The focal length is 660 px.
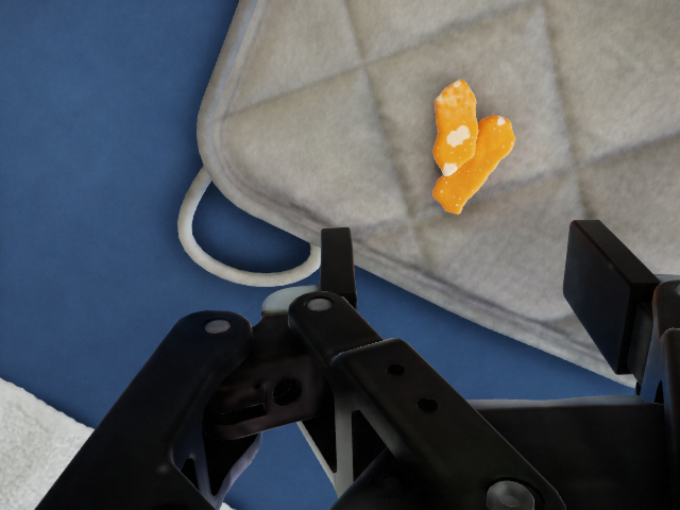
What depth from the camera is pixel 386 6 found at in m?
0.193

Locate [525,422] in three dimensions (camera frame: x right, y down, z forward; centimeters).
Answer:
(2.6, 2.4, 9.4)

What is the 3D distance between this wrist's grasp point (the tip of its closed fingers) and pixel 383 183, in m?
0.050

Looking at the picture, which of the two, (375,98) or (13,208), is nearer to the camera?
(375,98)

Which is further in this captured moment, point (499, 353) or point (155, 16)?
point (499, 353)

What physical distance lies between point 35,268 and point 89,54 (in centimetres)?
8.1

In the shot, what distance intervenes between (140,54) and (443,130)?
0.327ft

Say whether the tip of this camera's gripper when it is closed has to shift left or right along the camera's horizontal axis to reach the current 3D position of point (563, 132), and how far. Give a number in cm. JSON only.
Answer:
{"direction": "right", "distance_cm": 4.0}

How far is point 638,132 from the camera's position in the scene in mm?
204

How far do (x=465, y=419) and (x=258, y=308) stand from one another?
165 mm

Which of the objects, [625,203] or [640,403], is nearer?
[640,403]

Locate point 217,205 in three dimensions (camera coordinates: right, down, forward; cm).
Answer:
(-4.3, -1.7, 22.9)

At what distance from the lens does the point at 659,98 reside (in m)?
0.199

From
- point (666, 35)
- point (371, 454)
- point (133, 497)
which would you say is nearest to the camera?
point (133, 497)

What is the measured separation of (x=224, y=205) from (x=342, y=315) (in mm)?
122

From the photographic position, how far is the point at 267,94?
205 millimetres

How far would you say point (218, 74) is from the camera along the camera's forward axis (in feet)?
0.669

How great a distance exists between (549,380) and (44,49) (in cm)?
21.4

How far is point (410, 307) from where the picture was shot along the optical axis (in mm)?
242

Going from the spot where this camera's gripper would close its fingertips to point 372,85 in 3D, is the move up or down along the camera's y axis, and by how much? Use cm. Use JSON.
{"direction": "up", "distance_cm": 5.2}

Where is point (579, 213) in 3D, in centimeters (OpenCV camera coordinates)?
(7.9, -1.4, 21.5)

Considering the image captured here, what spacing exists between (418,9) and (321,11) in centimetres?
2.8

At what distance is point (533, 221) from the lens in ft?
0.706

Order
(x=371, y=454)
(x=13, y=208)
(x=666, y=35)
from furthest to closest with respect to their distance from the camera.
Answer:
(x=13, y=208)
(x=666, y=35)
(x=371, y=454)

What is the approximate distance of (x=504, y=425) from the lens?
0.306ft

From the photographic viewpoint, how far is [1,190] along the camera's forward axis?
0.753 ft

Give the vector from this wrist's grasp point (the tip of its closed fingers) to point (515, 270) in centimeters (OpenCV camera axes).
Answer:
(3.0, 0.6, 5.1)
